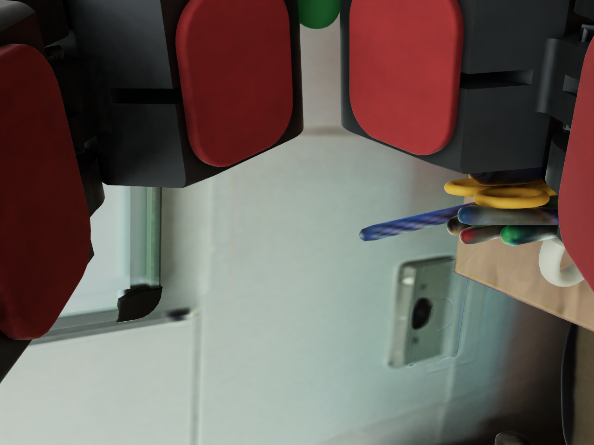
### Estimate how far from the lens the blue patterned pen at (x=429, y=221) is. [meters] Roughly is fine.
roughly 0.30 meters

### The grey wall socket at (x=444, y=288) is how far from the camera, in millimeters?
roughly 628 millimeters

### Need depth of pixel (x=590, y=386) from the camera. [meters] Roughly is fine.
roughly 0.56 meters

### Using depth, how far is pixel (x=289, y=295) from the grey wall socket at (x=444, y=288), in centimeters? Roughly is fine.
roughly 19 centimeters

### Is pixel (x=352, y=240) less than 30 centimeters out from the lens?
no

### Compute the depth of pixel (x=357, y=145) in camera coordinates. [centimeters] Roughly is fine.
roughly 53 centimeters

